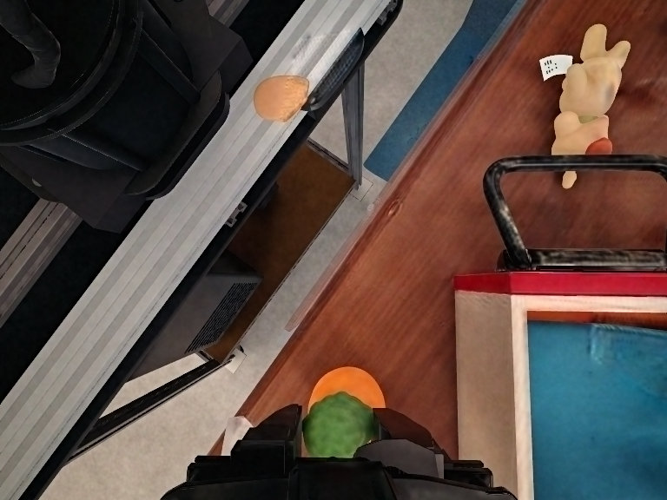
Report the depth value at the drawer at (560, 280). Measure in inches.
~5.6 in
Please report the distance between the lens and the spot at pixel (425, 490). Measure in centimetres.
~10.4 cm
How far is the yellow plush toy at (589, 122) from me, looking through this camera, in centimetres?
~20.8 cm
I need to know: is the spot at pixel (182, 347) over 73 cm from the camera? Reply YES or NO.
NO
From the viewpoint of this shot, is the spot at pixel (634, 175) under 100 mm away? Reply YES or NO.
NO
